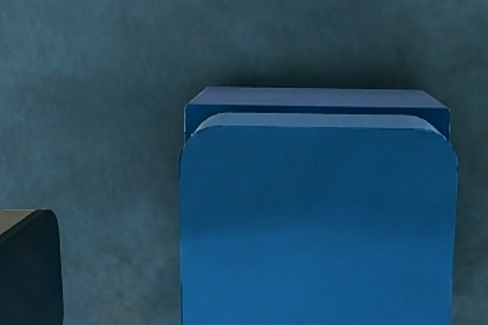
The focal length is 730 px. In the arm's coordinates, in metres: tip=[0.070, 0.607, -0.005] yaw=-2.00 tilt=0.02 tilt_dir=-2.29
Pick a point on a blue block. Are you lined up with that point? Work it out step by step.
Blue block: pixel (353, 175)
Going straight down, the gripper lands at: (323, 203)
Offset right in the image ≈ 0.006 m
Offset up in the image ≈ 0.006 m
Image right, in the arm's axes = (cos(yaw), sin(yaw)) = (cos(-2.00), sin(-2.00)) = (-0.416, -0.909)
Image up, in the arm's axes = (-sin(yaw), cos(yaw)) = (0.909, -0.416)
Move = offset right × image right + offset up × image up = 0.006 × (-0.416, -0.909) + 0.006 × (0.909, -0.416) = (0.003, -0.008) m
New position = tip + move = (0.070, 0.607) + (0.003, -0.008) = (0.073, 0.599) m
Length of the move = √(0.003² + (-0.008)²) = 0.009 m
Lined up (within 0.02 m)? 0.009 < 0.02, so yes
